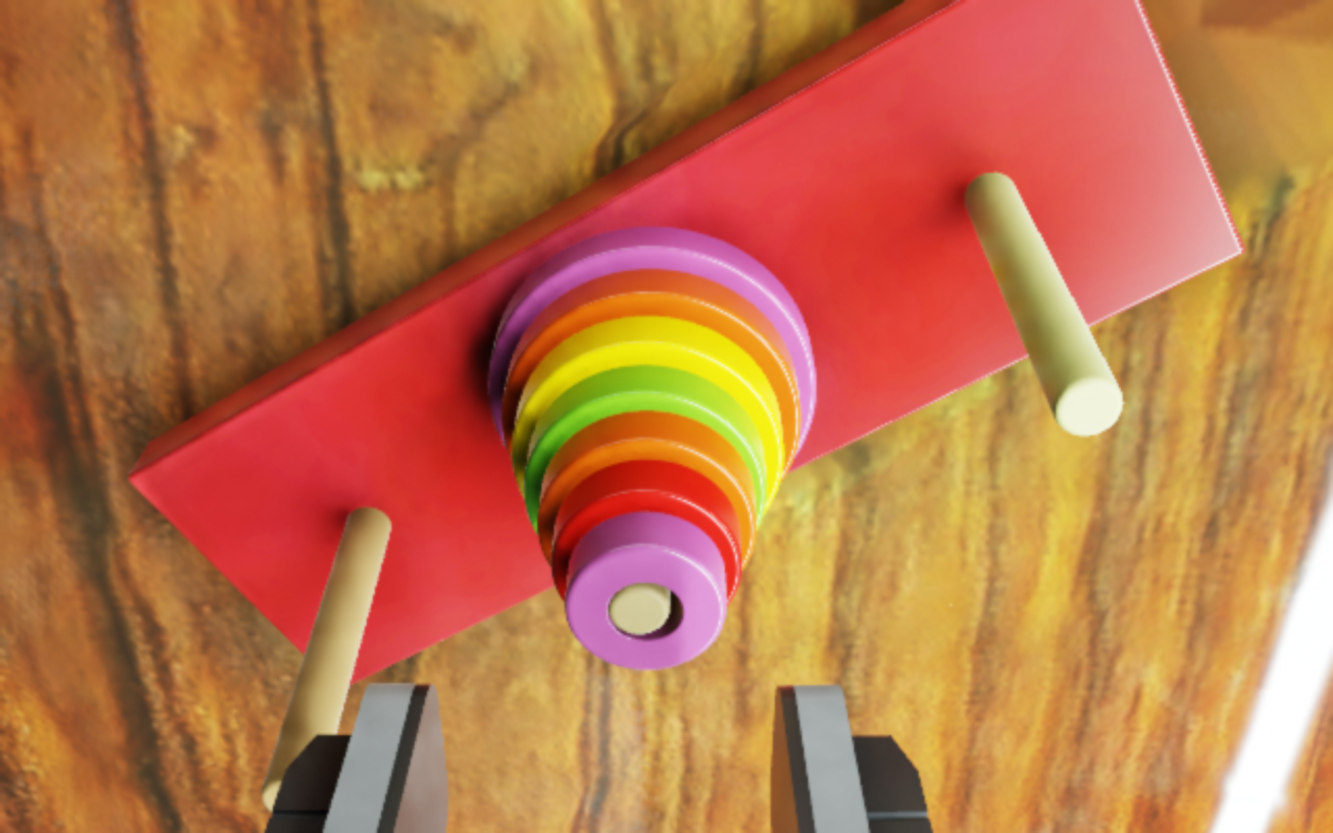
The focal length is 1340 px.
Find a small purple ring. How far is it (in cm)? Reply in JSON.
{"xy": [667, 548], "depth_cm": 16.4}
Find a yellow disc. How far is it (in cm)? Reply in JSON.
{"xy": [715, 355], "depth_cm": 18.9}
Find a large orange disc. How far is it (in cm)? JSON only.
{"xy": [625, 298], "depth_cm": 19.3}
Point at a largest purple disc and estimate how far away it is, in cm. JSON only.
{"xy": [592, 261], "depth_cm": 20.0}
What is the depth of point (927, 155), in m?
0.199
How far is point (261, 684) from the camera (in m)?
0.274
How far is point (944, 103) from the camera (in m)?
0.195
